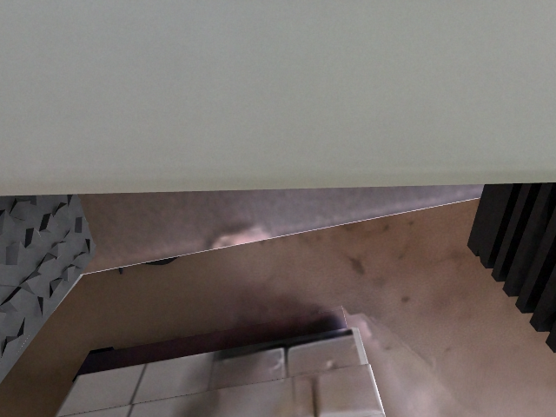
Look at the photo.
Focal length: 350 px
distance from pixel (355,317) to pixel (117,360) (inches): 32.1
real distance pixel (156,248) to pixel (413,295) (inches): 46.2
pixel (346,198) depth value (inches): 6.2
